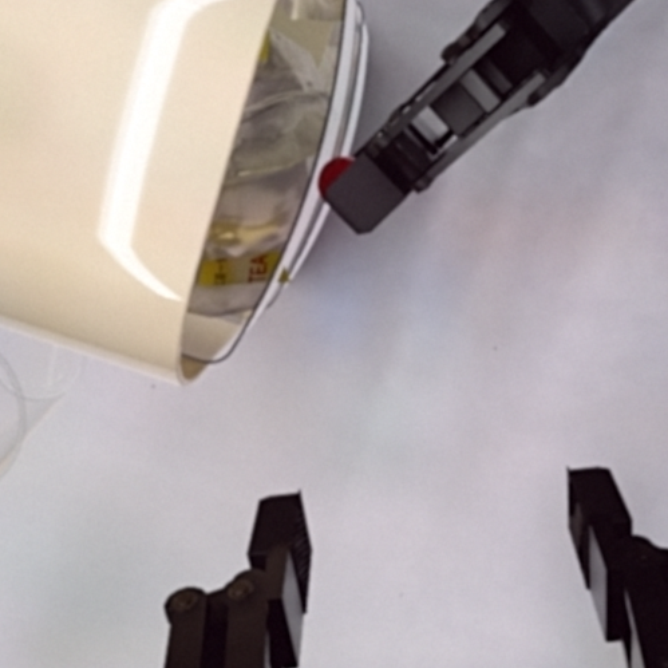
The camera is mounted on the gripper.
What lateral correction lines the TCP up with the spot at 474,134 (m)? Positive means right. 0.013
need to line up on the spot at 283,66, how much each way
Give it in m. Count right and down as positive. (-0.041, -0.065)
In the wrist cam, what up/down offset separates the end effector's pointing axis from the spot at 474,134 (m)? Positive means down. -0.061
